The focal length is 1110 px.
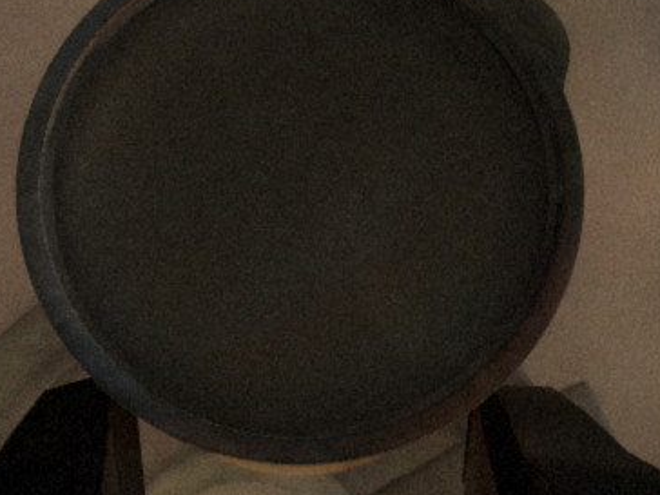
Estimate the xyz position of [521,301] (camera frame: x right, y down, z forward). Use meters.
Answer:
(0.021, 0.006, 0.124)

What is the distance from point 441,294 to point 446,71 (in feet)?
0.089

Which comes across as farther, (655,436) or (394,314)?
(655,436)

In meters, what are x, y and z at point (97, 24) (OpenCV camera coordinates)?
(-0.027, -0.026, 0.130)

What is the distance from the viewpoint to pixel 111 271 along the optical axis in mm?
125

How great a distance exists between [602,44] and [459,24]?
0.358ft

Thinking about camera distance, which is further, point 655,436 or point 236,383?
point 655,436

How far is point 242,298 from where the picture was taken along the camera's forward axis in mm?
125

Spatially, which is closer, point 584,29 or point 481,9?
point 481,9

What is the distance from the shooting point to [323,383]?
0.122 metres

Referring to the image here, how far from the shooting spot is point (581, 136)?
229mm

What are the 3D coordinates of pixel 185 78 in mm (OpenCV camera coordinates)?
(-17, -20, 131)

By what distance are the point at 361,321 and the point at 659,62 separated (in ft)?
0.443

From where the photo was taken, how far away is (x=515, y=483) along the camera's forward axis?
12.9 centimetres

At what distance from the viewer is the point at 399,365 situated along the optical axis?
0.123m

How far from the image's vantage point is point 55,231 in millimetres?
125

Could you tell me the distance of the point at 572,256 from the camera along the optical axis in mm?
124

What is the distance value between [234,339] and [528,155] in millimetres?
40

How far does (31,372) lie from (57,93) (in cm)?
9.3

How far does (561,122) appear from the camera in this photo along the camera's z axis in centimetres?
12.8

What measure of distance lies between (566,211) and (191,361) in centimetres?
4.5
